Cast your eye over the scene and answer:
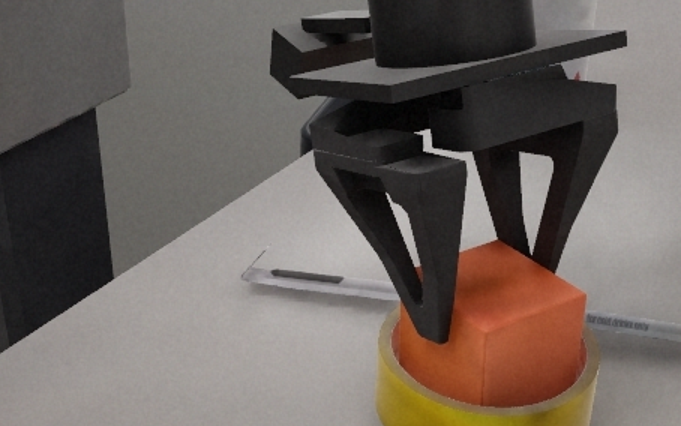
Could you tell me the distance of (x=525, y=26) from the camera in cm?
36.2

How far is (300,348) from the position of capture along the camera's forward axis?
46.0cm

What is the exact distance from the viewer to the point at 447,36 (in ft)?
1.155

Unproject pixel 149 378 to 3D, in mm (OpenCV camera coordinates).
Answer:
(-79, 69, 440)

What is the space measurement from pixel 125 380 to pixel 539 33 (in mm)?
216

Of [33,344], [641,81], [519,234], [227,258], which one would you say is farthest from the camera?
[641,81]

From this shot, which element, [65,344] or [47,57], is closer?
[65,344]

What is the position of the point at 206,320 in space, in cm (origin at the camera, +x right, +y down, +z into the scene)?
(-6.0, 4.8, 47.7)

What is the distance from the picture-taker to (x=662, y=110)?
68.9cm

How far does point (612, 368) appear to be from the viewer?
1.483ft

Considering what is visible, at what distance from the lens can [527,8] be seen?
0.363 m

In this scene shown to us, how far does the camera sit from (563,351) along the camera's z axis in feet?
1.298

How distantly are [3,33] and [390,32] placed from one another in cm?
42.9

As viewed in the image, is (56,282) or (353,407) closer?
(353,407)

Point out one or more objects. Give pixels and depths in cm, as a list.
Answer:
- yellow tape roll [440, 422]: 38.6 cm
- white paper wrapped straw [339, 285]: 48.9 cm

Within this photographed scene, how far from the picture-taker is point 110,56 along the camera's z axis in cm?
80.9

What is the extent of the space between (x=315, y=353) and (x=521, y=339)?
4.30 inches

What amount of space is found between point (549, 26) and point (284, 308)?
248 mm
